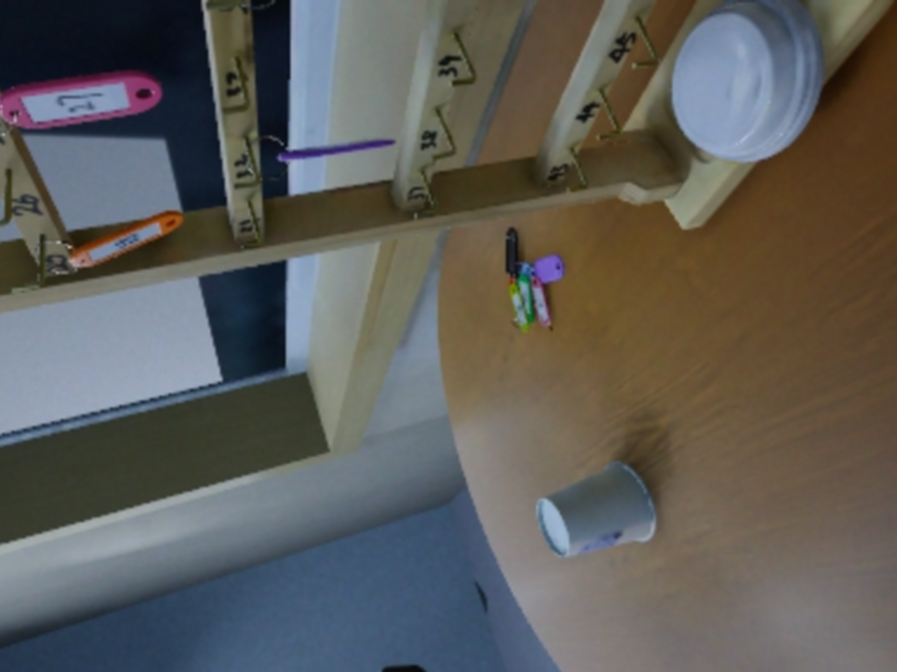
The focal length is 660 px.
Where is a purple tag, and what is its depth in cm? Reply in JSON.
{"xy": [382, 141], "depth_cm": 27.2}
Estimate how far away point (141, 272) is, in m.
0.317
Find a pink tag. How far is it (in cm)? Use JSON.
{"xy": [80, 92], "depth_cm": 21.3}
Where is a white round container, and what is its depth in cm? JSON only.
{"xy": [745, 97], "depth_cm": 32.2}
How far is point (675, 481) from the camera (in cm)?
50.4
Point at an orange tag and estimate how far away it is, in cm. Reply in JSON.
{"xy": [127, 235], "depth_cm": 28.1}
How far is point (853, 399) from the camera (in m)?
0.347
